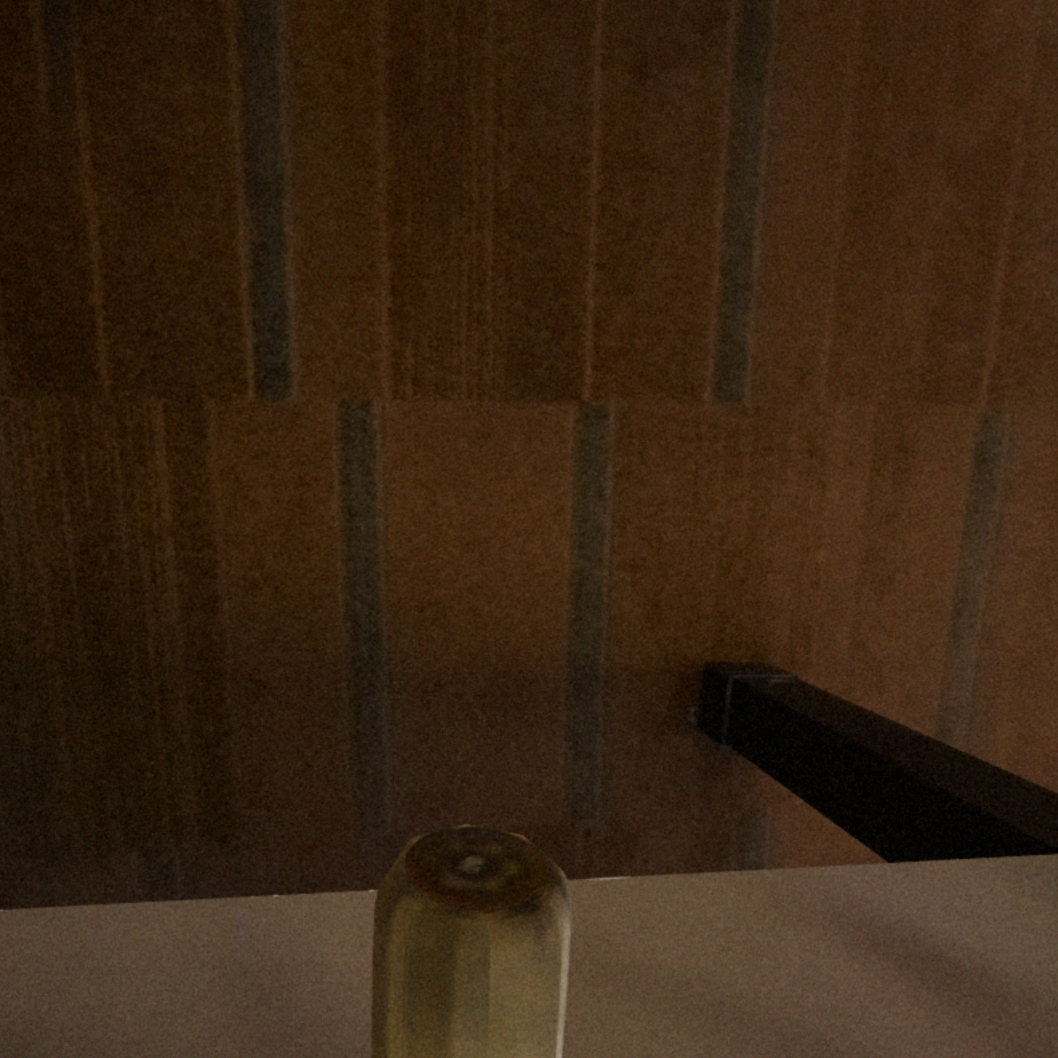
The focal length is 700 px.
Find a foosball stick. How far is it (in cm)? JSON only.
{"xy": [468, 915], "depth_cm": 11.6}
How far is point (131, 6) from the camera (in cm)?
79.0
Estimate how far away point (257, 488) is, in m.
0.906
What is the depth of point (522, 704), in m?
1.011
